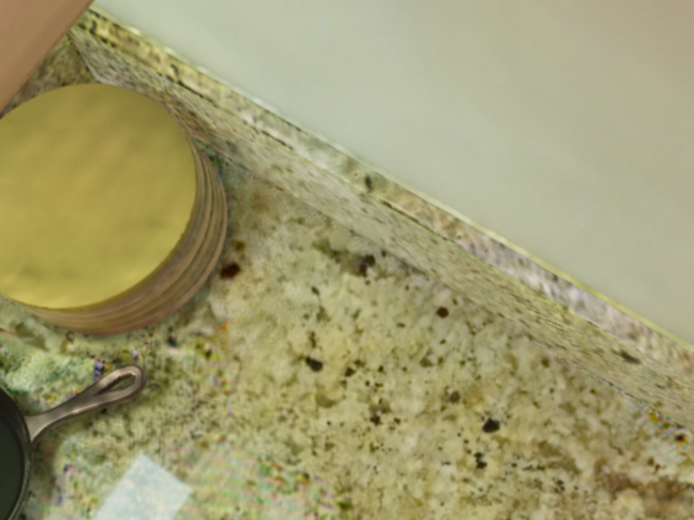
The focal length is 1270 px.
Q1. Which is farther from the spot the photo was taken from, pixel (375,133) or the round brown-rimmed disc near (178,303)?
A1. The round brown-rimmed disc near (178,303)

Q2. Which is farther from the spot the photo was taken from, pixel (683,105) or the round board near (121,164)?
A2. The round board near (121,164)

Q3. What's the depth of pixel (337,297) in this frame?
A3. 100.8 cm

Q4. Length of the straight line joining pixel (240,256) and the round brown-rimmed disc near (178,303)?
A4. 6.3 cm

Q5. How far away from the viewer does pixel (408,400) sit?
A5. 96.8 cm

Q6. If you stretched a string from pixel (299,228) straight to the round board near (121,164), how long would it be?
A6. 15.4 cm

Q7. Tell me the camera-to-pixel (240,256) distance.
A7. 103.2 cm

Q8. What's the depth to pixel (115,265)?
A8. 94.9 cm

